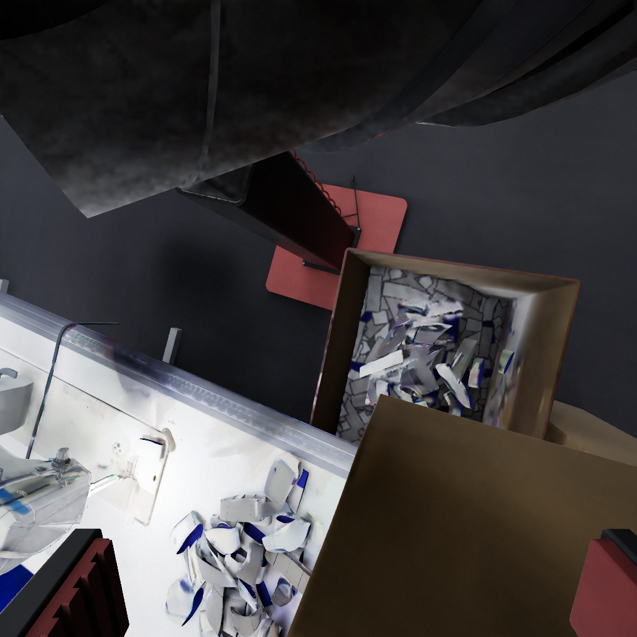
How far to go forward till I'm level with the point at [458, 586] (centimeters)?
7.0 cm

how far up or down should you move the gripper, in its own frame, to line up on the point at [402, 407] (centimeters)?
down by 17.5 cm

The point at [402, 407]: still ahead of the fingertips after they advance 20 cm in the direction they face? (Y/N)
Y

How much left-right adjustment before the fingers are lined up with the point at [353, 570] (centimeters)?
right by 1.1 cm

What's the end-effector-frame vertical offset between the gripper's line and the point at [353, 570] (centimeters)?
down by 10.1 cm

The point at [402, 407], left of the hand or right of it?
right

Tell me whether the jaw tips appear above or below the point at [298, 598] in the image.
above

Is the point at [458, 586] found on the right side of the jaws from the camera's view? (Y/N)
Y

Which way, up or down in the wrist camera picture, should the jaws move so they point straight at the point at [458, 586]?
down

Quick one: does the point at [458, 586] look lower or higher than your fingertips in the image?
lower

